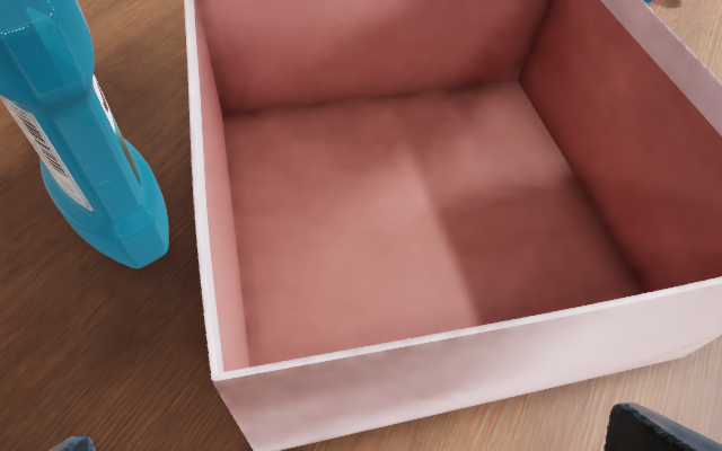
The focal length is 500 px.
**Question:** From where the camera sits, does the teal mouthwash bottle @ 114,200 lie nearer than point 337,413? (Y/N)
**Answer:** N.

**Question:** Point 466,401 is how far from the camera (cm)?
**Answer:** Point 466,401 sits about 19.5 cm away.

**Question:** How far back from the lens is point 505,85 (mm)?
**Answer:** It's 319 mm away.

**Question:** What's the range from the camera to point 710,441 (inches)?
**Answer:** 3.0 in from the camera.

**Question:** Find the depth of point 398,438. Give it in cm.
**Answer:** Looks like 19.8 cm.

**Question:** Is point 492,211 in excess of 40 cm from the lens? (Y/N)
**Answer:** N.

